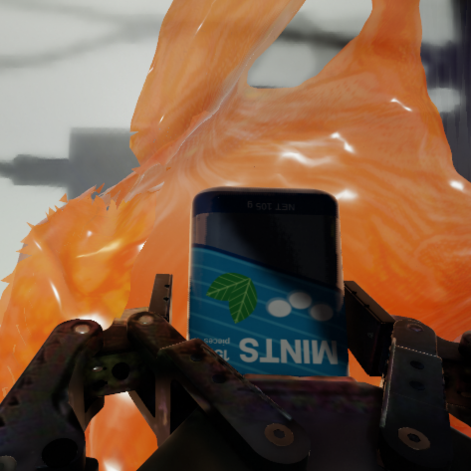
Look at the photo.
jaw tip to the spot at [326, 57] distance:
13.4 cm
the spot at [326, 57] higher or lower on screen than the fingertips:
higher
